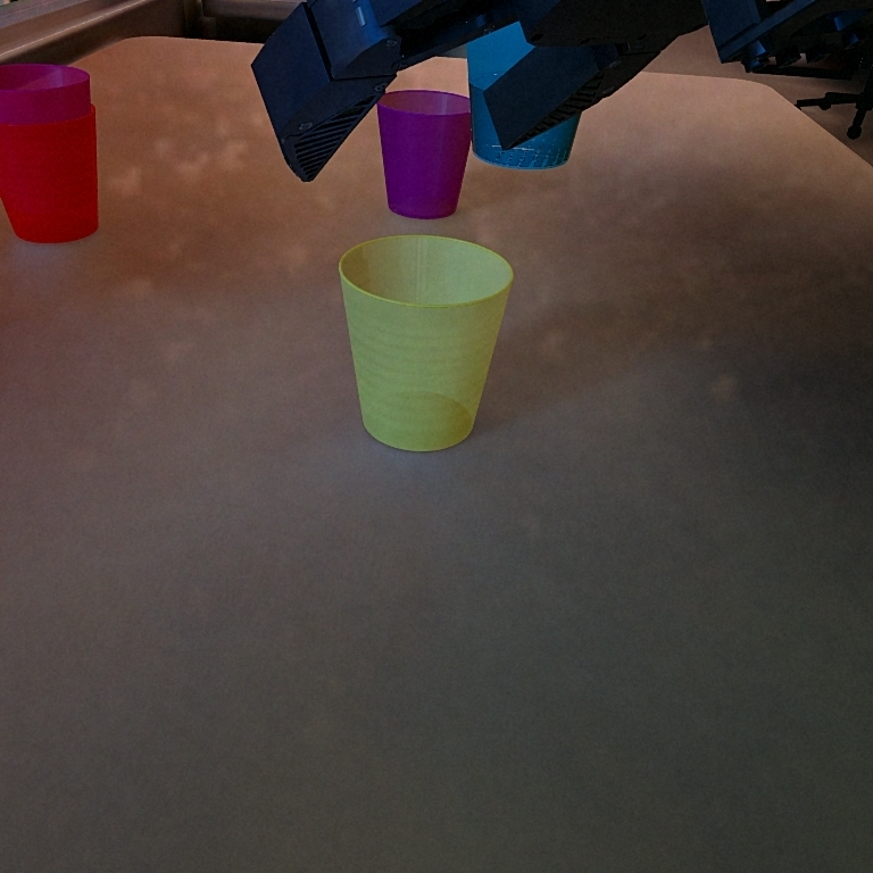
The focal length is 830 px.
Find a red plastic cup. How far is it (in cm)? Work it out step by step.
Location: (42, 184)
Edge pixels: (47, 123), (50, 243)
Span in the image = sqrt((50 - 47)**2 + (243 - 123)**2) = 120 px
True span ~ 8.0 cm
Distance = focal length * true span / span in the image = 830 * 8.0 / 120 = 55.3 cm
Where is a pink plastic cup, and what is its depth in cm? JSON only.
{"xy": [66, 89], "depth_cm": 51.1}
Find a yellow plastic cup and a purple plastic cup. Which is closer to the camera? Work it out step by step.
Yellow plastic cup: pixel (396, 308), depth ~ 33.6 cm
Purple plastic cup: pixel (423, 175), depth ~ 61.6 cm
Comparison: 33.6 < 61.6
Answer: yellow plastic cup
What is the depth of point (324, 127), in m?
0.272
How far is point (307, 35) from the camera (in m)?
0.241
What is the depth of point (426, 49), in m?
0.241
